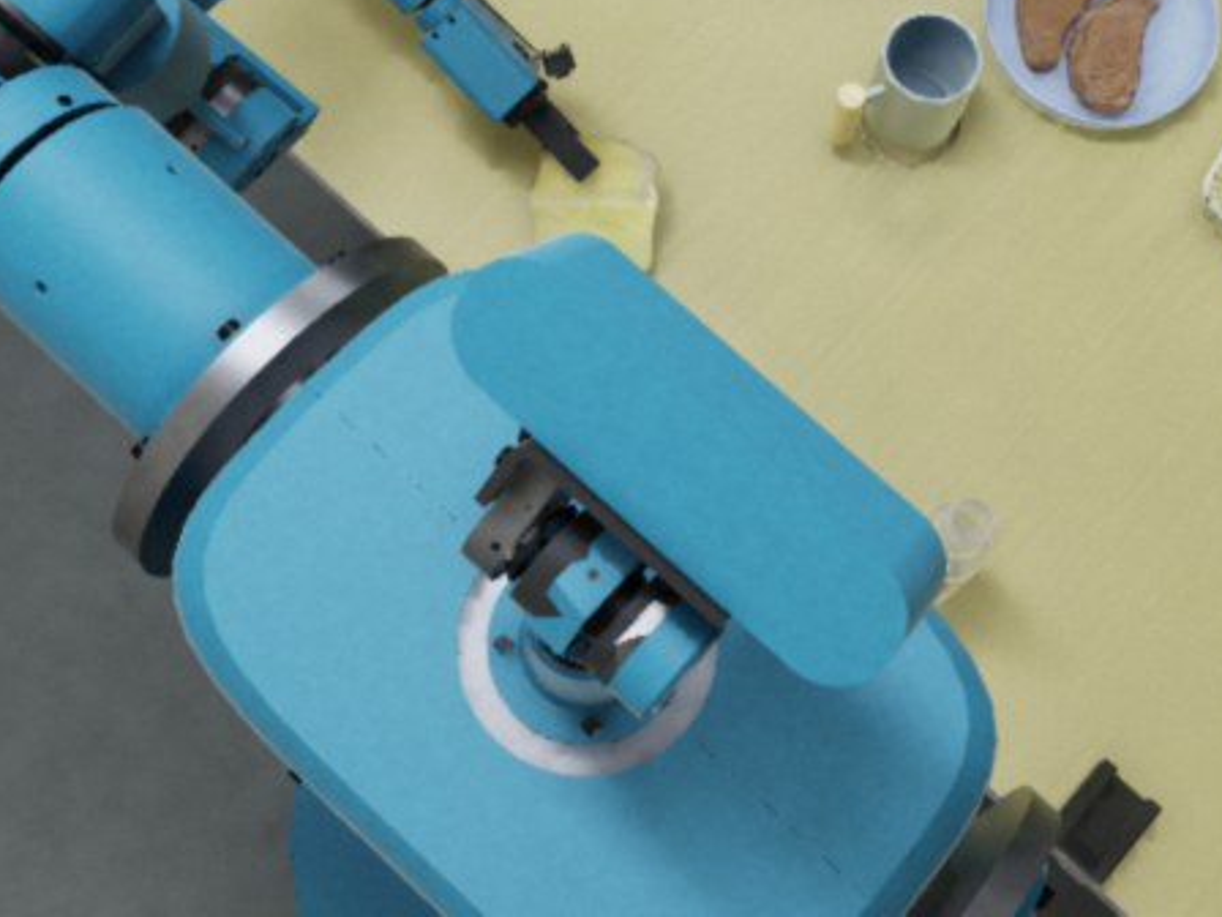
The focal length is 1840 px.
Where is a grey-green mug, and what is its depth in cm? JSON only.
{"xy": [915, 83], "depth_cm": 159.0}
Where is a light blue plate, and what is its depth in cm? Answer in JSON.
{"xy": [1174, 58], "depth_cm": 162.8}
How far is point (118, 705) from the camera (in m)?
2.099
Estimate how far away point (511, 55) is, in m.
1.402
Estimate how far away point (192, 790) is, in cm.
207.8
